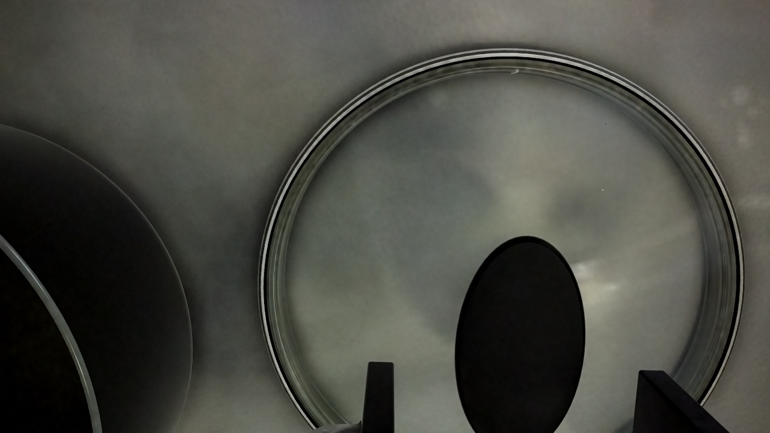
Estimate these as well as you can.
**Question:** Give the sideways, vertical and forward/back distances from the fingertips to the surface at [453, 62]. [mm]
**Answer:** 13 mm left, 92 mm up and 45 mm forward to reach the surface at [453, 62].

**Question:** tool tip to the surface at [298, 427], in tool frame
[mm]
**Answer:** Approximately 71 mm left, 49 mm down and 63 mm forward.

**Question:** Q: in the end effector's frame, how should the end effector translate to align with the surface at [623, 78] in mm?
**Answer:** Move 42 mm right and 87 mm up to align with the surface at [623, 78].

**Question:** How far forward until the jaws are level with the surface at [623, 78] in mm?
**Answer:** 45 mm in the pointing direction.

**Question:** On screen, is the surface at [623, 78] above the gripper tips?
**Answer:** Yes.

